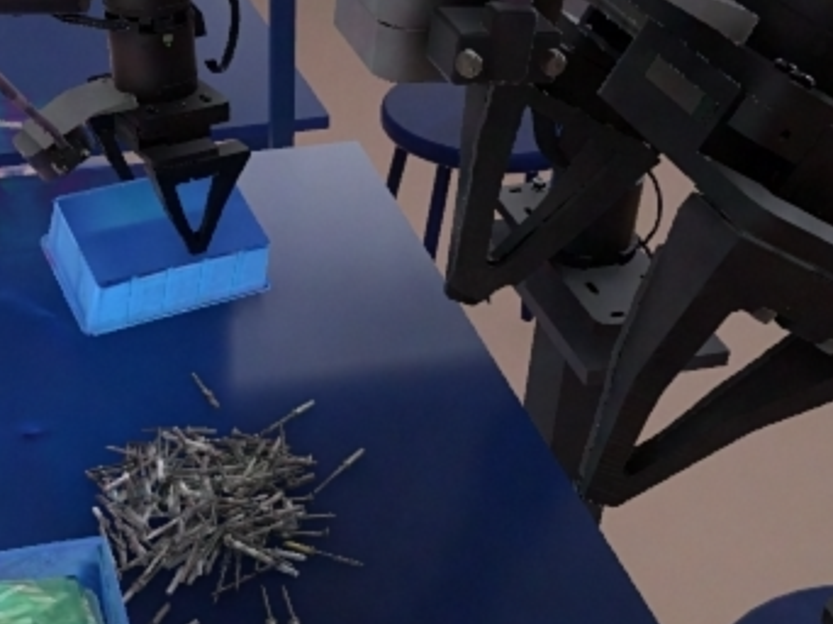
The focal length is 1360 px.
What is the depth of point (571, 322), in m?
0.941
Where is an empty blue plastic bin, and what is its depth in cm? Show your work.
Position in the image: (88, 254)
Edge pixels: (138, 177), (174, 314)
Size in pixels = √((174 − 138)² + (314 − 177)²) = 142 px
Physical size ≈ 10.1 cm
Distance from the camera = focal length × physical size ÷ size in pixels = 1360 × 10.1 ÷ 142 = 96.7 cm
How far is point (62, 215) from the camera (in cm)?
94.3
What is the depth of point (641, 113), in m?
0.297
